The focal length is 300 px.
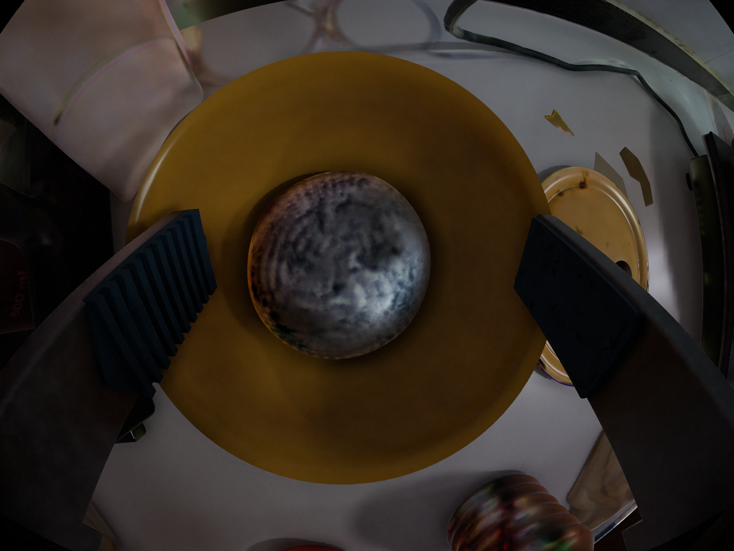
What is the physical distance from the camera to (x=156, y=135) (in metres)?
0.127

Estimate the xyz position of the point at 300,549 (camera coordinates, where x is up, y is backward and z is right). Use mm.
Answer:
(-184, -141, -45)

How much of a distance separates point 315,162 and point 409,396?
110mm

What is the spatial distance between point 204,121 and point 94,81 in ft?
0.241

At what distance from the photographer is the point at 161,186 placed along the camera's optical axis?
81 mm

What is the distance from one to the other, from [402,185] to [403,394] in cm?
9.4

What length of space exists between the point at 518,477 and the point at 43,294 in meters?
0.288

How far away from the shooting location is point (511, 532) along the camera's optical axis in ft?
0.374

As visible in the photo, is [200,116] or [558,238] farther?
[200,116]

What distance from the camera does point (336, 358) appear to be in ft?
0.417

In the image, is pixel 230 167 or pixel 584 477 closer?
pixel 230 167

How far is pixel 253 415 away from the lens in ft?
0.315

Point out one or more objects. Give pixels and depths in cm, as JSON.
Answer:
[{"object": "round scrubber", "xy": [348, 227], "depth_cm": 11.5}, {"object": "dark power cord", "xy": [458, 6], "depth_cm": 7.9}]

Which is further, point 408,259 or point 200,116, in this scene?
point 408,259

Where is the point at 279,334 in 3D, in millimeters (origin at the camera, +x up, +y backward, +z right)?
(-24, -120, -36)

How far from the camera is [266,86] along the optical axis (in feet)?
0.275

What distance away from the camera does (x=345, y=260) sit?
115mm

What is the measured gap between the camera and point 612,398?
40mm
